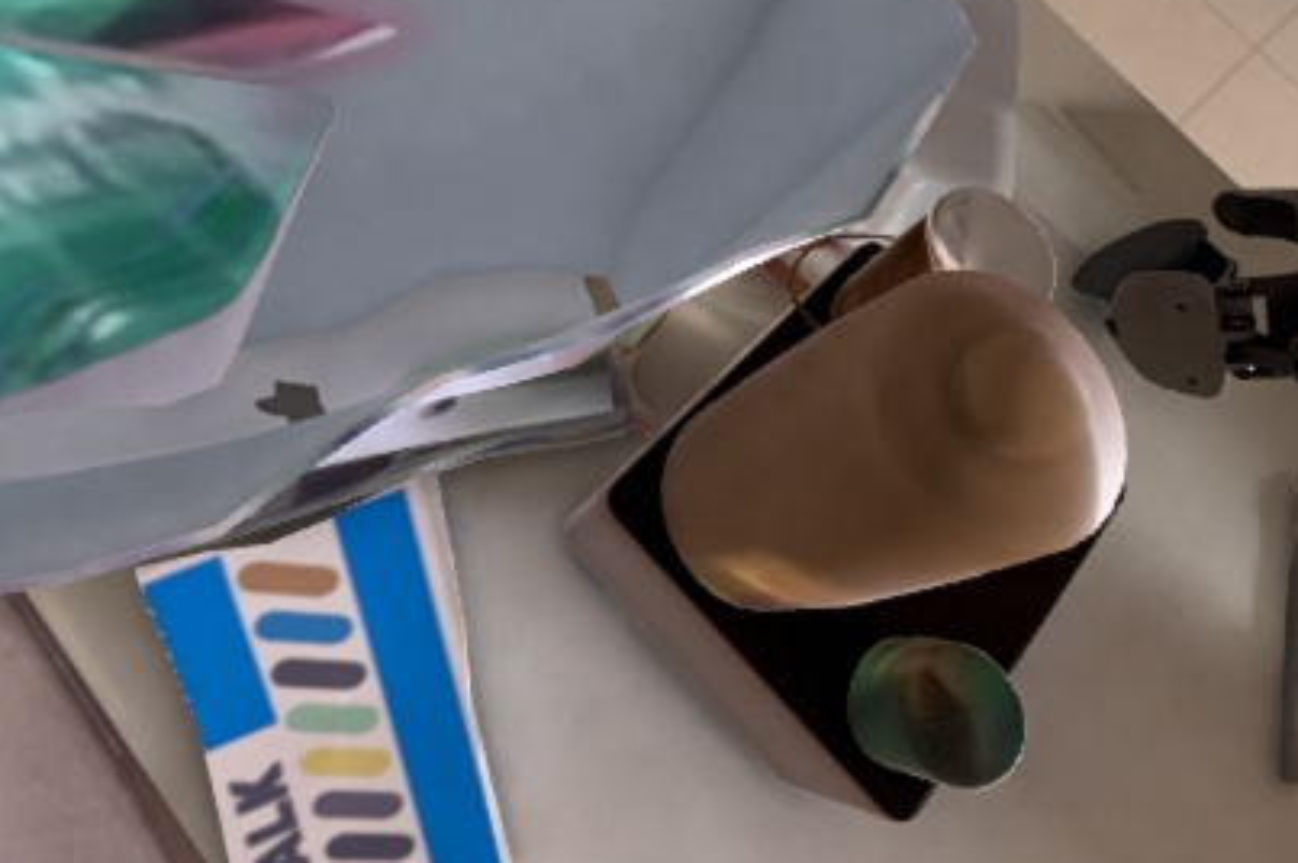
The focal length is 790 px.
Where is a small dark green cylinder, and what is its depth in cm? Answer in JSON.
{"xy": [893, 697], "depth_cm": 21.2}
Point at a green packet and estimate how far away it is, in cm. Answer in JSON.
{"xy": [49, 198], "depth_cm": 11.2}
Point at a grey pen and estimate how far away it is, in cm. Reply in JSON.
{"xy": [1289, 748], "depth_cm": 34.0}
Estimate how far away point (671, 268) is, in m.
0.232
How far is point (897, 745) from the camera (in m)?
0.211
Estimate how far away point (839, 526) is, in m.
0.165
